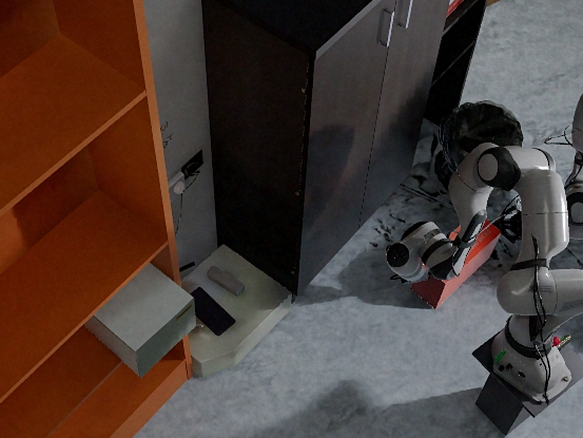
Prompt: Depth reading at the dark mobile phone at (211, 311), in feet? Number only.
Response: 9.4

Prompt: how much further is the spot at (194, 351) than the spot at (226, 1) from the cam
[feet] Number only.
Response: 2.2

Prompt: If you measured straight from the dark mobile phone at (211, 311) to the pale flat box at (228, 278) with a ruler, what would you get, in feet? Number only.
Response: 0.4

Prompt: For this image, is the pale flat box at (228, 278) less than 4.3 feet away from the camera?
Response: no

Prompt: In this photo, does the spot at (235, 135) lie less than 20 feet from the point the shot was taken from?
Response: yes

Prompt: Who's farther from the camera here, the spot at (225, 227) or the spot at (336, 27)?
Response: spot at (225, 227)

